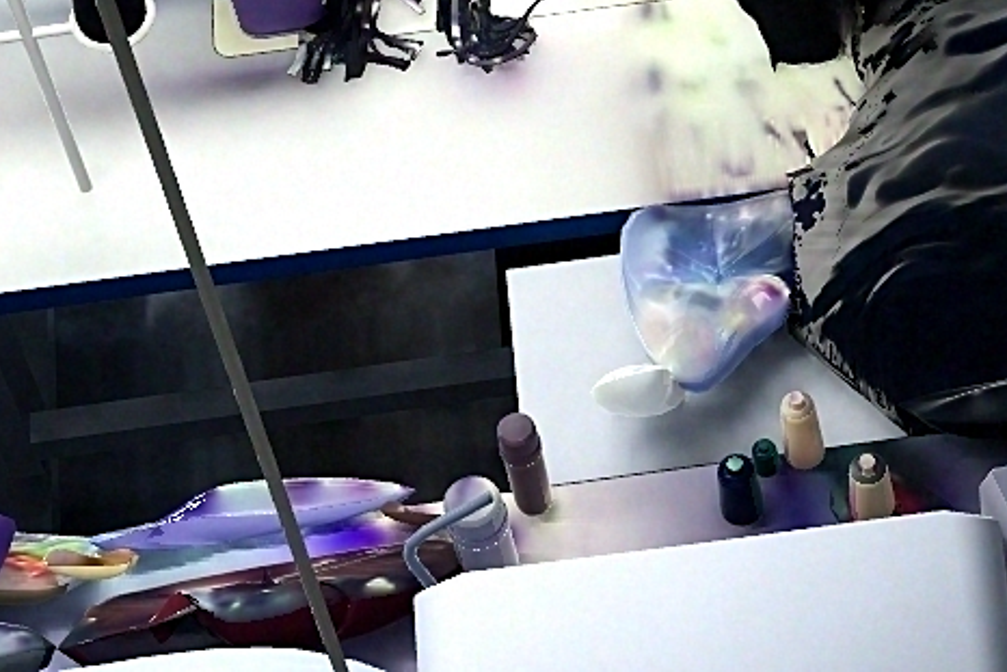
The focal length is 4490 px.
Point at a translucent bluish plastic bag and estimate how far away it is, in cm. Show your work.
Pixel: (705, 312)
Endpoints: (624, 304), (795, 284)
Apparent size = √((795 − 624)² + (304 − 284)²) = 172 px
Physical size ≈ 16.0 cm
Distance = focal length × physical size ÷ apparent size = 4490 × 16.0 ÷ 172 = 417.7 cm
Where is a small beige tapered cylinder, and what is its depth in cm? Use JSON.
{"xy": [865, 502], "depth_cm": 403.8}
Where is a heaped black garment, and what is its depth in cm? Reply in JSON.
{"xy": [997, 266], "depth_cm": 409.9}
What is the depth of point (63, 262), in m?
4.372
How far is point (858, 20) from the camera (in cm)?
438.8
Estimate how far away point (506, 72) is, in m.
4.426
